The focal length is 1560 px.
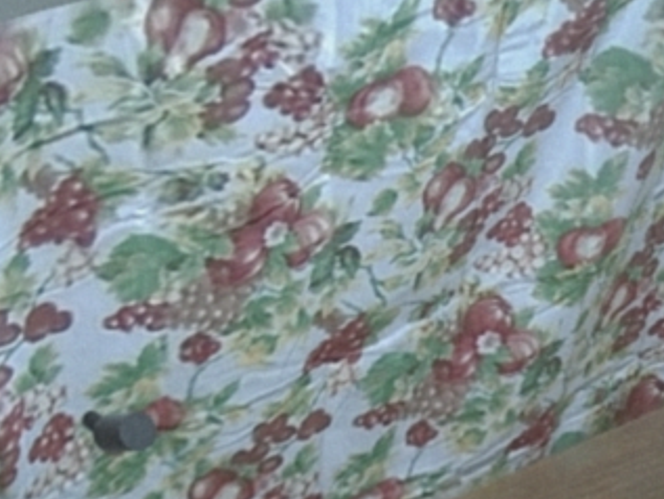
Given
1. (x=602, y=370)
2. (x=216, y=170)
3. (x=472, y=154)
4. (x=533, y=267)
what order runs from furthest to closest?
1. (x=602, y=370)
2. (x=533, y=267)
3. (x=472, y=154)
4. (x=216, y=170)

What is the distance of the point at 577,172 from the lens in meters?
1.80

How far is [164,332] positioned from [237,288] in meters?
0.09

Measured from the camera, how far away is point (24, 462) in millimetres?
1531

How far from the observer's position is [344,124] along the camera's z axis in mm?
1545

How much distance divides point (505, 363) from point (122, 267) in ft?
1.98

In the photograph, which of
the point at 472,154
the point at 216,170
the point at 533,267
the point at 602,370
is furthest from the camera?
the point at 602,370

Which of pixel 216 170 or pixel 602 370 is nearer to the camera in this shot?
pixel 216 170

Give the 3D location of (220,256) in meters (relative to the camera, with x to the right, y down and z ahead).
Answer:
(-0.111, 0.007, 1.552)

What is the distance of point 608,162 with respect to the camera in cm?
179.3

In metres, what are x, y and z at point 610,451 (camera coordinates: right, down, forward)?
(0.379, 0.275, 2.119)

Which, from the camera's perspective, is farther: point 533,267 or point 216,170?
point 533,267

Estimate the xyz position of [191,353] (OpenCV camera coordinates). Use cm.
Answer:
(-14.5, 10.7, 161.0)

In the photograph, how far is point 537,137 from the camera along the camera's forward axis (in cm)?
174.0

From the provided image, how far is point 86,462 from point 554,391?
0.67 meters

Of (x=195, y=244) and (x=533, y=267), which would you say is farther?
(x=533, y=267)

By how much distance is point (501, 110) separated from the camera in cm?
166.1

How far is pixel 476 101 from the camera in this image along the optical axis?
63.98 inches

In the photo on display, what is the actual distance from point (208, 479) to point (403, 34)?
0.56 metres

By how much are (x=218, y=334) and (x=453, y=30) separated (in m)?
0.39

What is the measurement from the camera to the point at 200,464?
1.72 meters

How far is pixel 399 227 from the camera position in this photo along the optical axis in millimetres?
1668

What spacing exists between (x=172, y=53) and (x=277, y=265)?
304 millimetres
